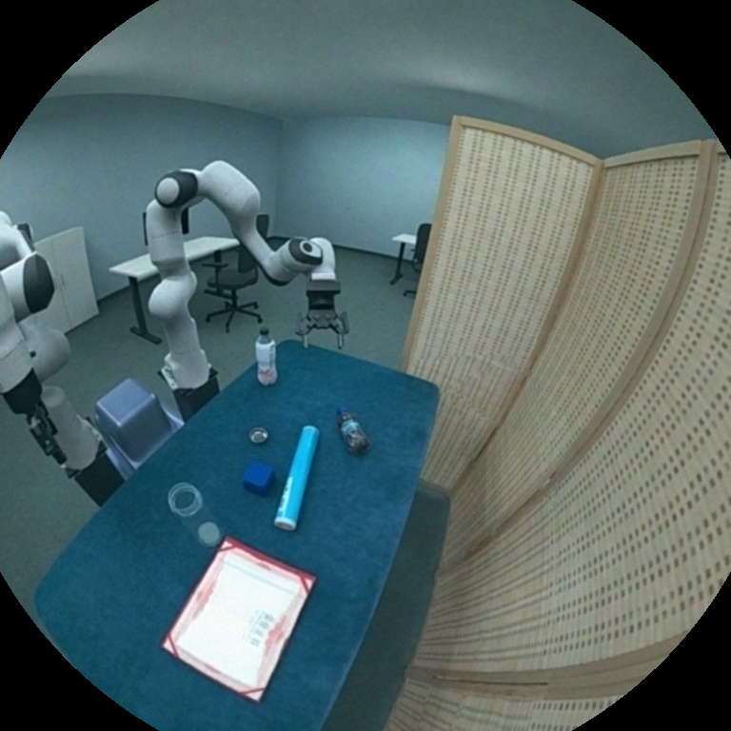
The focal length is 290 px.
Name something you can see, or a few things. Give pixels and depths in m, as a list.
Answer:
- clear cylindrical container [187,511]: 0.391 m
- dark cola bottle [358,437]: 0.763 m
- bright blue long roll [309,433]: 0.767 m
- blue block [262,483]: 0.602 m

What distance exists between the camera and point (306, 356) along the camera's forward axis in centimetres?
115.0

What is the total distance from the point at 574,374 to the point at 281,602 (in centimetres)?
87.3

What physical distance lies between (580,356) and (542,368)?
0.243m

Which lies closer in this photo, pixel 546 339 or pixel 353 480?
pixel 353 480

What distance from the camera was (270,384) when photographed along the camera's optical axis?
97.1cm

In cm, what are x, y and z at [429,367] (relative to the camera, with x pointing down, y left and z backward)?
(1.0, -26.1, -115.4)

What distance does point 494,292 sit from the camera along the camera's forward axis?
90.9 centimetres

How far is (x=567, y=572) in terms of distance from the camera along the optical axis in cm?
34.8

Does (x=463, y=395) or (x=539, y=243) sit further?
(x=463, y=395)

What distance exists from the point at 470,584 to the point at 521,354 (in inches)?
32.79

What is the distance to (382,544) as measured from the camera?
22.50 inches

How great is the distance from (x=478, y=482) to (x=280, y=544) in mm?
914

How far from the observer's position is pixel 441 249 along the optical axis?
0.918m

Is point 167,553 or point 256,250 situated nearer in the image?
point 167,553

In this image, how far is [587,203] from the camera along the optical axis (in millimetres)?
620

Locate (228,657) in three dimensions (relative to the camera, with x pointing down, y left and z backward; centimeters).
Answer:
(54.3, 25.4, -29.5)

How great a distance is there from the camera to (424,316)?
3.483 feet
